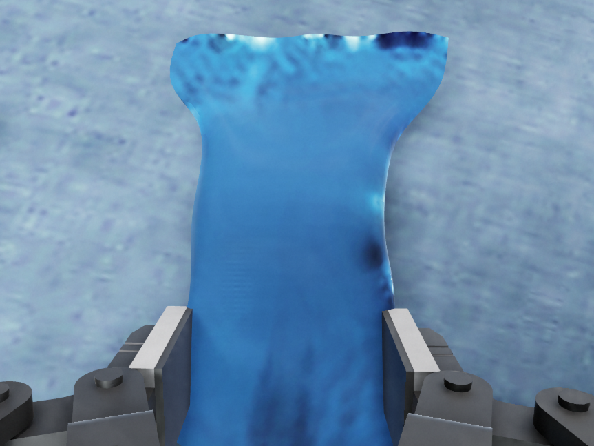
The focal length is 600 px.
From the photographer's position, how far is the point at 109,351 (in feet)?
0.59

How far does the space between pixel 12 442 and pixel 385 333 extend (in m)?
0.08

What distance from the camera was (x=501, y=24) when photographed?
21.7 centimetres

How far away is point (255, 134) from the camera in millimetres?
155

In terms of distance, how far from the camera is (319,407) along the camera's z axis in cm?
14.6

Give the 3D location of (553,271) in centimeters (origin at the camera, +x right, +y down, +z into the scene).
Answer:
(8.0, 1.5, 18.8)

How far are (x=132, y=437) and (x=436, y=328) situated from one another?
118 mm

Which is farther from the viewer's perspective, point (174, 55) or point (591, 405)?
point (174, 55)

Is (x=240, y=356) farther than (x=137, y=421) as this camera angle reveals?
Yes

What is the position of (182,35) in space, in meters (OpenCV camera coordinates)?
(-0.041, -0.067, 0.215)

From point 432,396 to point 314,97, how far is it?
0.09 m

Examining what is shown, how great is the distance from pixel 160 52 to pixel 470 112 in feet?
0.36

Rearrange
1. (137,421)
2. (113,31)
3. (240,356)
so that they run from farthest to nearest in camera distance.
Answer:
(113,31), (240,356), (137,421)

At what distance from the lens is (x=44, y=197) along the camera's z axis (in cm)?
19.5

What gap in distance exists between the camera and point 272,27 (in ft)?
0.71

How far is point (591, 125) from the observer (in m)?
0.20

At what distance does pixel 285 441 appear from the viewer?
0.477 feet
